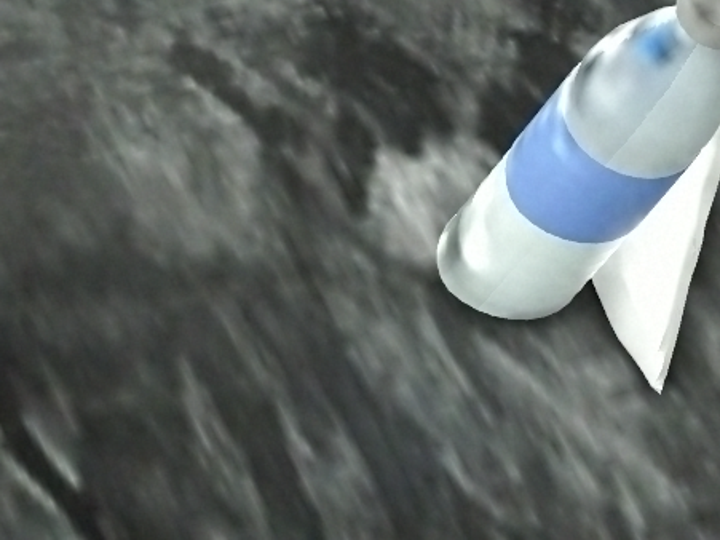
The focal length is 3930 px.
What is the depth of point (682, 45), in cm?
150.6
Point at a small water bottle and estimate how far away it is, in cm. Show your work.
Pixel: (602, 130)
Opposite edges: (551, 97), (667, 191)
Size in the image = sqrt((667 - 551)**2 + (191 - 97)**2) = 149 px
Real size ~ 6.0 cm
Depth = focal length * real size / size in the image = 3930 * 6.0 / 149 = 158.3 cm
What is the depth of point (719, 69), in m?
1.51
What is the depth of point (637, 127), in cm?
152.2
